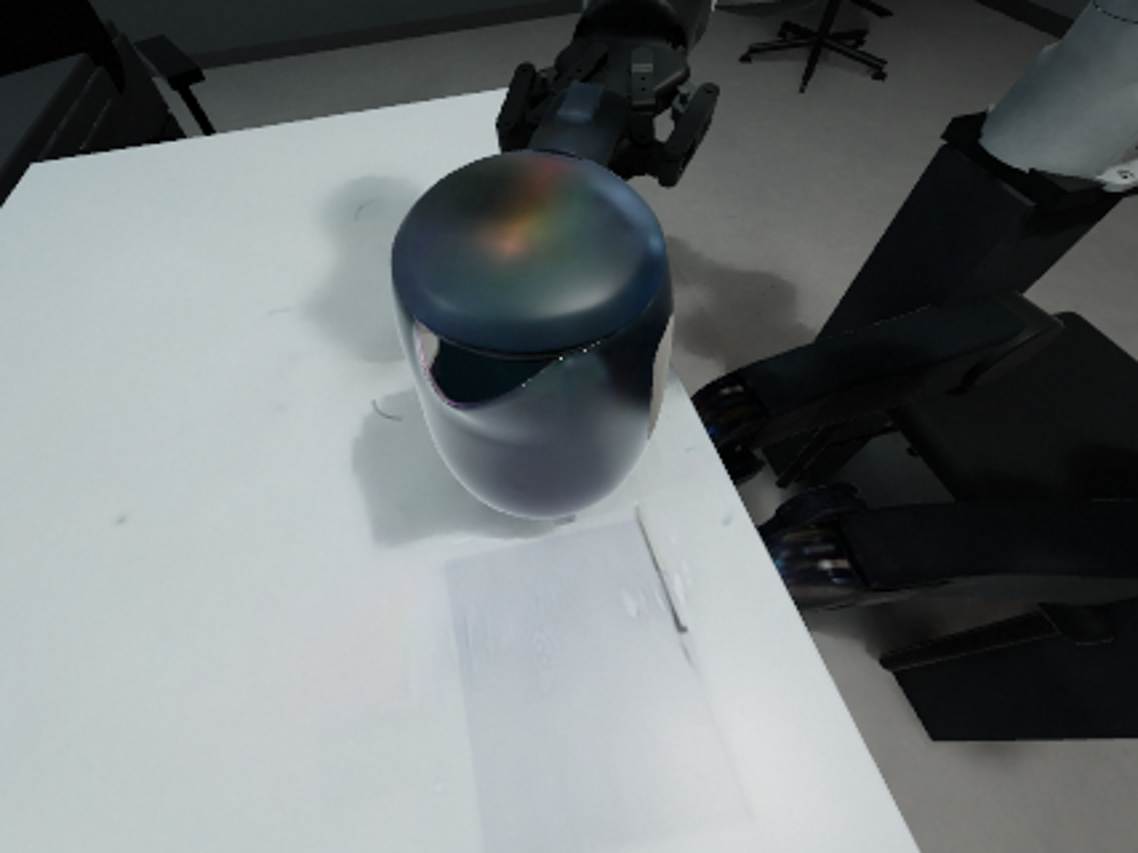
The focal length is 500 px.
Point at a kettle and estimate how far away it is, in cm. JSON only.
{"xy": [569, 275], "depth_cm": 18.6}
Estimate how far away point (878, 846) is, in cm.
26.7
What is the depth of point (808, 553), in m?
0.554
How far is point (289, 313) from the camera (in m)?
0.532
